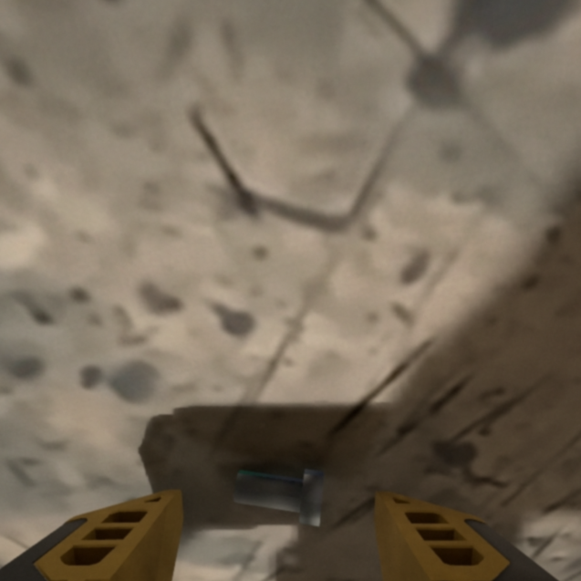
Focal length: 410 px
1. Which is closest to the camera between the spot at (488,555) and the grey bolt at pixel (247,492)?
The spot at (488,555)
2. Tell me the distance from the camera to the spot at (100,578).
Roughly 3.3 inches
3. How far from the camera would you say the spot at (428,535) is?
Roughly 4.3 inches
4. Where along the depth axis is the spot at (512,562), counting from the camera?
Roughly 3.6 inches
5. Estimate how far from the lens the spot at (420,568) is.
Roughly 3.5 inches
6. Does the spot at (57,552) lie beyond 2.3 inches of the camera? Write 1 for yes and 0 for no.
1
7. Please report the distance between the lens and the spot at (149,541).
Roughly 4.3 inches
